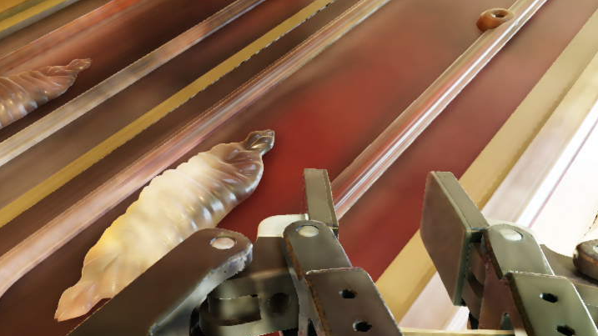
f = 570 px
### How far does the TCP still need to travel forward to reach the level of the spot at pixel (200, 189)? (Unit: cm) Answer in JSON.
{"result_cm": 10.4}

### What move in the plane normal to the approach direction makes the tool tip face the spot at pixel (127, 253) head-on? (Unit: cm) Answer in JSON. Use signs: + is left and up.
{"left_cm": 10.1, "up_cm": -6.4}

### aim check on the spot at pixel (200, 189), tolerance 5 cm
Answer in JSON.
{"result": false}

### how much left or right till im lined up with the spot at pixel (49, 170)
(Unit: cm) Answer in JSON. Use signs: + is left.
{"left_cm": 17.0}

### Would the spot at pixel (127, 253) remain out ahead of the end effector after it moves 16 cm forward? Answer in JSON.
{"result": false}

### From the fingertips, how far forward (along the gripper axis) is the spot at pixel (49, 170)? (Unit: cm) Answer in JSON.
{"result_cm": 17.2}

